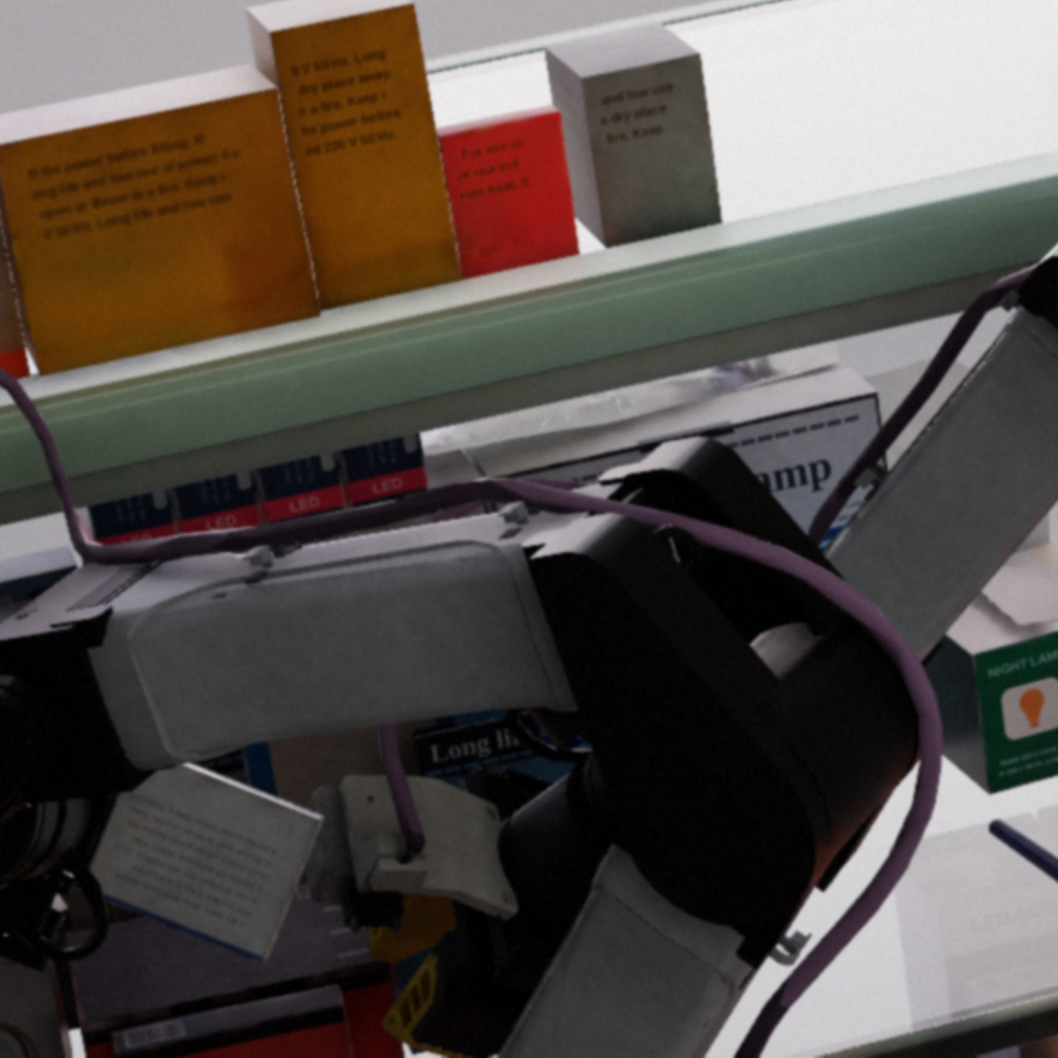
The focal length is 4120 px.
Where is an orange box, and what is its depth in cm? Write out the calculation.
Location: (93, 265)
Edge pixels: (123, 89), (176, 347)
Apparent size = sqrt((176 - 123)^2 + (347 - 89)^2) = 263 px
Physical size ≈ 10.1 cm
Depth = focal length * physical size / apparent size = 4120 * 10.1 / 263 = 158.2 cm
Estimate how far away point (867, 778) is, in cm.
121.2
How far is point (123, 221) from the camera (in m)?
1.529
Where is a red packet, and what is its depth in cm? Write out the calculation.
Location: (518, 188)
Edge pixels: (497, 115), (523, 266)
Apparent size = sqrt((523 - 497)^2 + (266 - 115)^2) = 153 px
Physical size ≈ 5.9 cm
Depth = focal length * physical size / apparent size = 4120 * 5.9 / 153 = 158.9 cm
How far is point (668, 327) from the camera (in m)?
1.558
